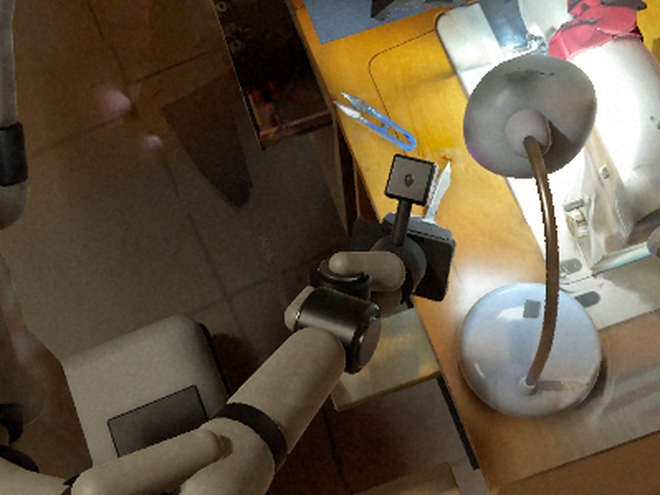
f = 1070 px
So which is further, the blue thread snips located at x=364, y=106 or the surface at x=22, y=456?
The blue thread snips located at x=364, y=106
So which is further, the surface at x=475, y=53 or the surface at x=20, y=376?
The surface at x=475, y=53
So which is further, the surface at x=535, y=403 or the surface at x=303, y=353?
The surface at x=535, y=403
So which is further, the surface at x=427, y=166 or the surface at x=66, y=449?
The surface at x=66, y=449
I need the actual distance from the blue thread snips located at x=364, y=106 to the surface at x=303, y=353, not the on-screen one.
Around 44.5 cm
